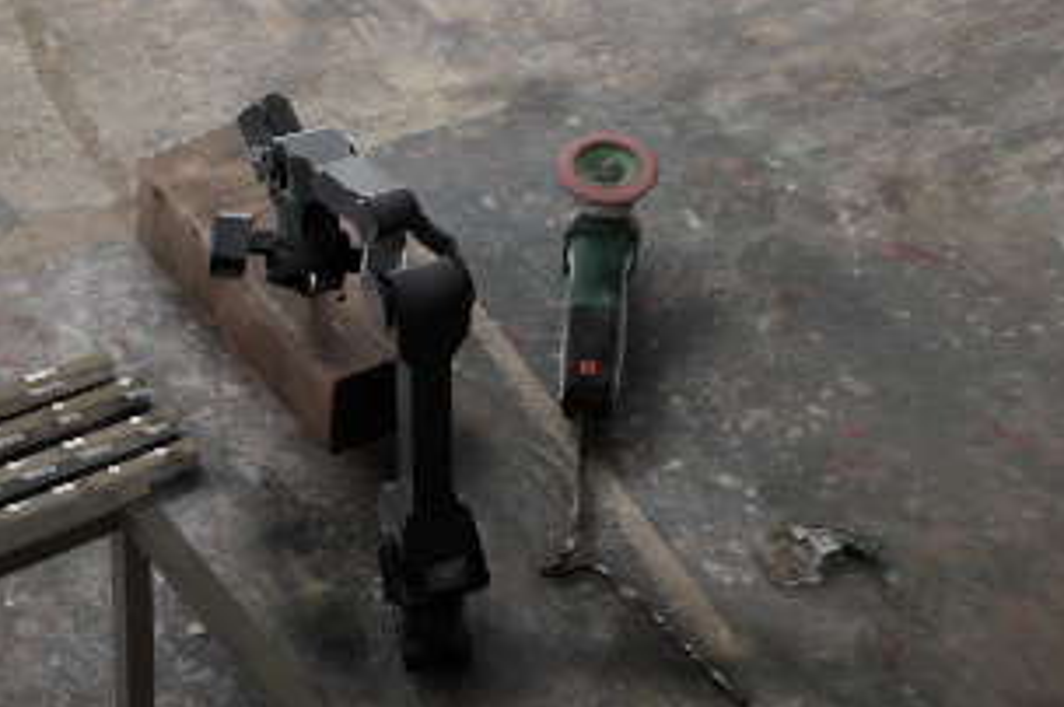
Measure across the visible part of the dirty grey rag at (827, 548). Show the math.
Actual size ≈ 10.7 cm
Edge pixels: (759, 556), (870, 544)
Size in pixels = √((870 - 759)² + (556 - 544)²) = 112 px
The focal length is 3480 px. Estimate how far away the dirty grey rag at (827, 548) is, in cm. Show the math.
Depth = focal length · actual size / size in pixels = 3480 · 10.7 / 112 = 332.5 cm
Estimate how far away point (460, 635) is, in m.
3.14
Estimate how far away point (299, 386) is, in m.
3.36
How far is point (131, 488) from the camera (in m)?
2.00
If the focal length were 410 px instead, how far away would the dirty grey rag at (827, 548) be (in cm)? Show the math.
Depth = focal length · actual size / size in pixels = 410 · 10.7 / 112 = 39.2 cm
